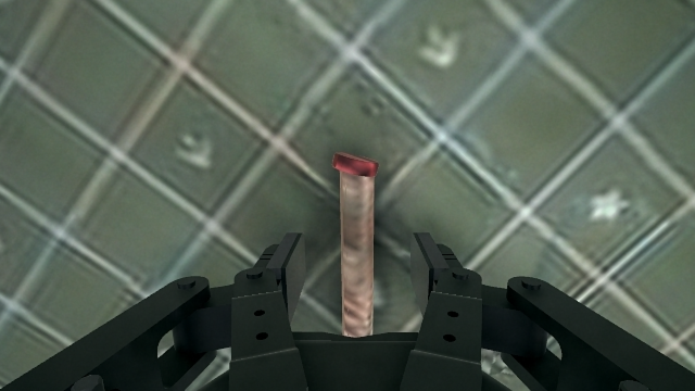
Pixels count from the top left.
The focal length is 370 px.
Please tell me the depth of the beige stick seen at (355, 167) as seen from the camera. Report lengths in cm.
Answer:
13.9cm.
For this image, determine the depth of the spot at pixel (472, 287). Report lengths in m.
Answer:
0.104m.
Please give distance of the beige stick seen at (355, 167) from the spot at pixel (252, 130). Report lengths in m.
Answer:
0.049m.
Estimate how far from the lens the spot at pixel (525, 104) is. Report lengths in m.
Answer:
0.150m.
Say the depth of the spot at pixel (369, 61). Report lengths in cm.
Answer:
14.7cm.
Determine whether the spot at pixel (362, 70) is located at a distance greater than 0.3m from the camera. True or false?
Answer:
False.
